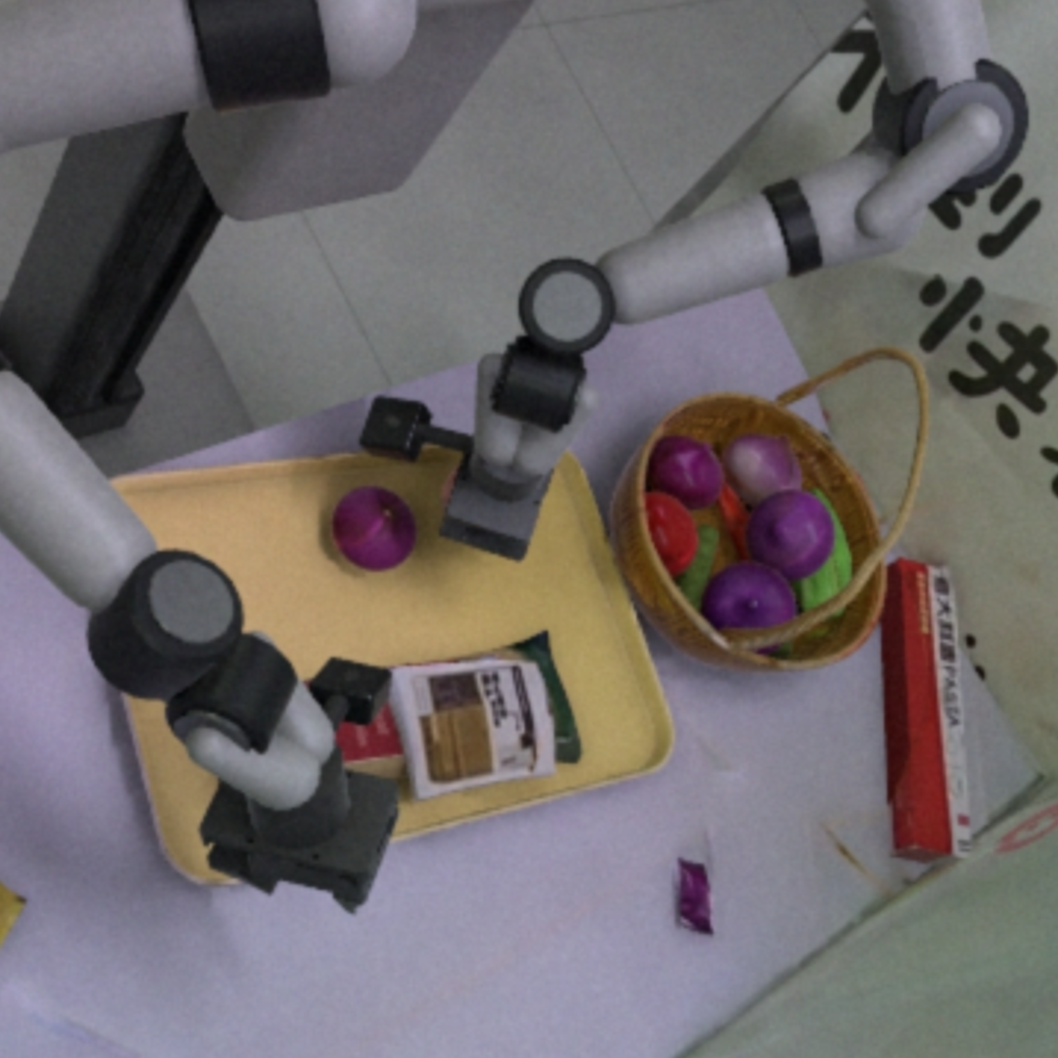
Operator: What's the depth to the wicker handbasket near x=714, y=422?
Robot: 1.48 metres
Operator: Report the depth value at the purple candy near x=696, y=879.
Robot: 1.33 metres
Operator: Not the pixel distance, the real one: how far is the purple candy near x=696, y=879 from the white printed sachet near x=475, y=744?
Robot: 0.23 metres
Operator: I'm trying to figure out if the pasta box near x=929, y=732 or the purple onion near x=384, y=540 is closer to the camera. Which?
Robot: The purple onion
